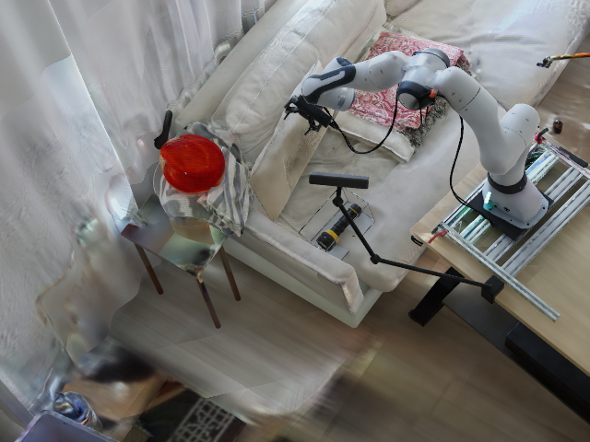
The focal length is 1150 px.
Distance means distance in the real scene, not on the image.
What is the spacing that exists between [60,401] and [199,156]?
3.455 feet

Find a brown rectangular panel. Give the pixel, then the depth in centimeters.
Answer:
(201, 226), 399.2 centimeters

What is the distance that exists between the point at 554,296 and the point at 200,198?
1.262 m

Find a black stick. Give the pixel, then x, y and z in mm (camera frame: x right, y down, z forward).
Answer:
(167, 122), at (-469, -364, 4234)

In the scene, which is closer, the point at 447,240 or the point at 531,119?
the point at 531,119

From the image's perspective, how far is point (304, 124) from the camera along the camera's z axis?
4.189m

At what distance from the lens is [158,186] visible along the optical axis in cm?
415.4

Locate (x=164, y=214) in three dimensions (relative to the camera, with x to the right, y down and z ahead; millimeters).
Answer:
(-481, -25, 4253)

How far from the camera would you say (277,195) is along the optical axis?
4214mm

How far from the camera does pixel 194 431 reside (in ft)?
14.415

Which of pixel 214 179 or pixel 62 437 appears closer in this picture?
pixel 214 179

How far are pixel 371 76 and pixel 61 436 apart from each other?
6.013 feet

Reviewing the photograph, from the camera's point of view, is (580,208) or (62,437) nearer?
(580,208)

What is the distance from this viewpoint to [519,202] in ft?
12.304

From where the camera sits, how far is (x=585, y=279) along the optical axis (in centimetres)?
372.3

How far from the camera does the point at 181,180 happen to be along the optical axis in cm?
402.9

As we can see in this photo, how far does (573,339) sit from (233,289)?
4.758 ft

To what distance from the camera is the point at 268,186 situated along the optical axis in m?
4.132

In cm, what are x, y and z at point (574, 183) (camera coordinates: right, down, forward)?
(93.9, -12.5, 387.2)
